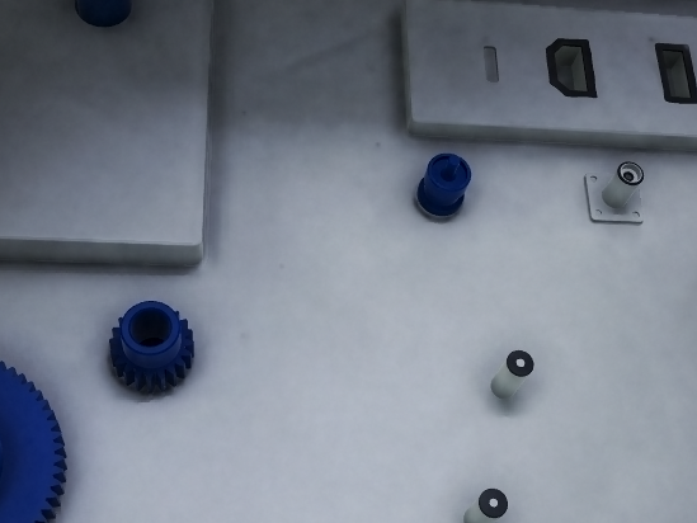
Of the surface at (246,15) and the surface at (98,371), the camera is farther from the surface at (246,15).
The estimated depth of the surface at (484,8) from the camera is 37.0 cm.
Of the surface at (646,317) and the surface at (484,510), the shallower in depth is the surface at (484,510).
The surface at (142,296) sits 31.8 cm from the camera.
